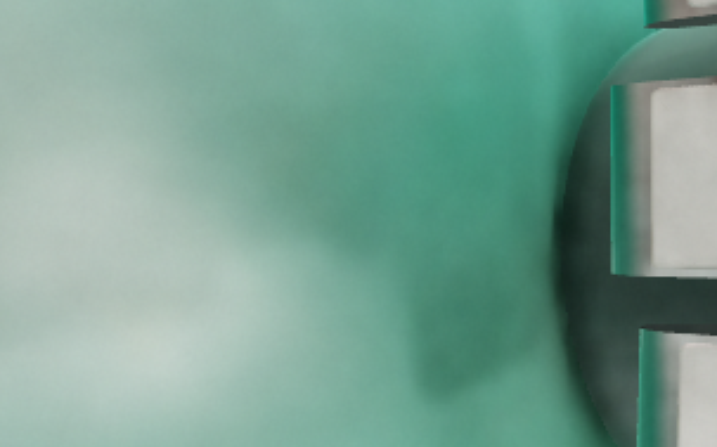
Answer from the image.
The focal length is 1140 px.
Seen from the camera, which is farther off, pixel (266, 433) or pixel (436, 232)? pixel (436, 232)
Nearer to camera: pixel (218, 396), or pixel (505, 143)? pixel (218, 396)
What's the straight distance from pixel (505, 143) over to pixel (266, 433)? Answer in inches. 3.4in
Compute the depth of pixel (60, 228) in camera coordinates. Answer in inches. 6.9in
